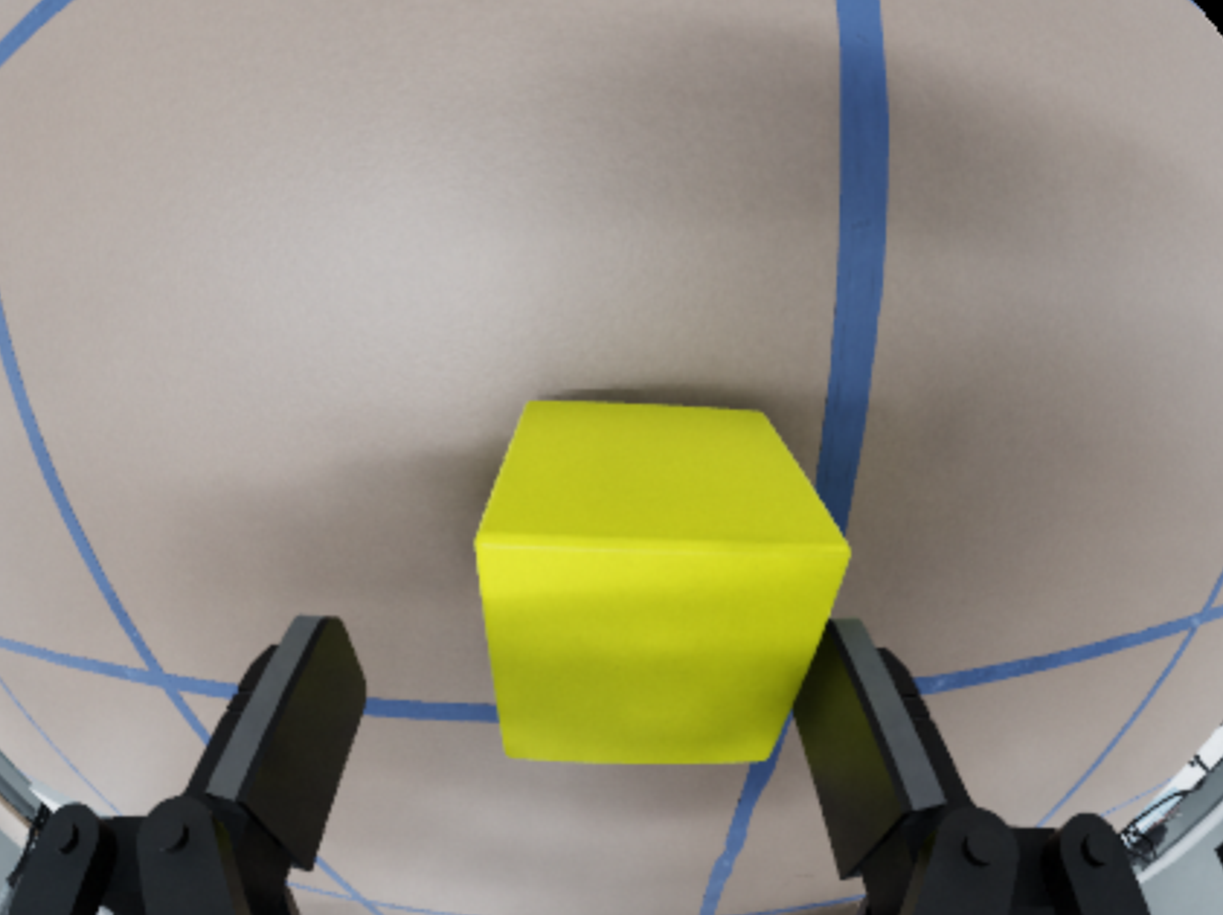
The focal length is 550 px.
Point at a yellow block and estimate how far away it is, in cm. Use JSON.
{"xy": [698, 530], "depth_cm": 6.9}
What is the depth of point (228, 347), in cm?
10.1
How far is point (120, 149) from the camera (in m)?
0.072
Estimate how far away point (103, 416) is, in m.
0.110
